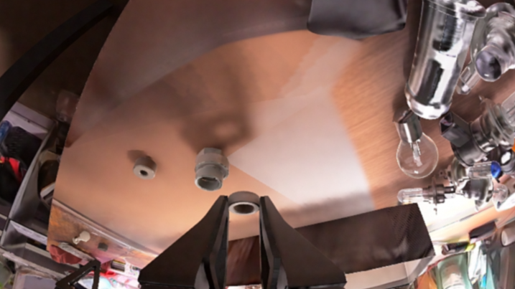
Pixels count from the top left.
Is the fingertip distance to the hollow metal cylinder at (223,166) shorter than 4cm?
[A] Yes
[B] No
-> [A]
